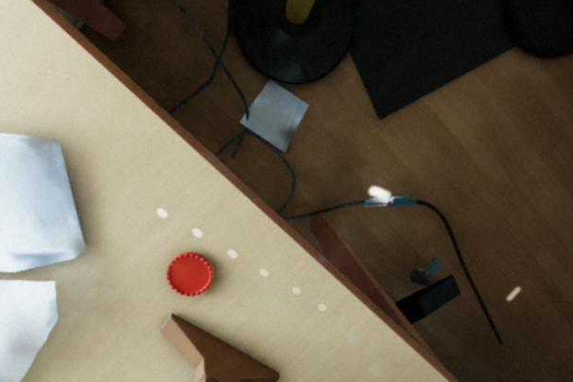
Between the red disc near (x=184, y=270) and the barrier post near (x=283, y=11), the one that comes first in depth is the red disc.
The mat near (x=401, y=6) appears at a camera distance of 34 inches.
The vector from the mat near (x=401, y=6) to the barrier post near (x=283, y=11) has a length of 14 inches.
